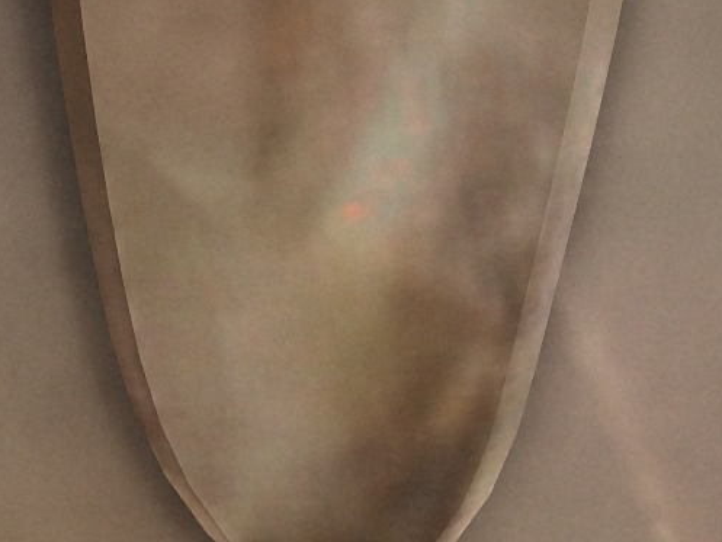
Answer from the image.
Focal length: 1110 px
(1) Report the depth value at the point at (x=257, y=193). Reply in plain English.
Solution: Measured from the camera, the point at (x=257, y=193) is 0.113 m away.
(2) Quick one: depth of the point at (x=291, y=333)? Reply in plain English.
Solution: The depth of the point at (x=291, y=333) is 0.120 m.
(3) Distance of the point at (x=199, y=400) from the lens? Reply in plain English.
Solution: The estimated depth of the point at (x=199, y=400) from the camera is 0.124 m.
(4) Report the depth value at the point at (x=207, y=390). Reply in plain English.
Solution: Relative to the camera, the point at (x=207, y=390) sits at a depth of 0.123 m.
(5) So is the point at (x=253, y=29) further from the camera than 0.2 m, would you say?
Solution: no
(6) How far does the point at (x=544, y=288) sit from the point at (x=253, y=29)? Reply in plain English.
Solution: The point at (x=253, y=29) and the point at (x=544, y=288) sit about 0.041 m from each other.
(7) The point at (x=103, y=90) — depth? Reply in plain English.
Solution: The range from the camera to the point at (x=103, y=90) is 0.108 m.
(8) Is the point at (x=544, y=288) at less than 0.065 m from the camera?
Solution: no
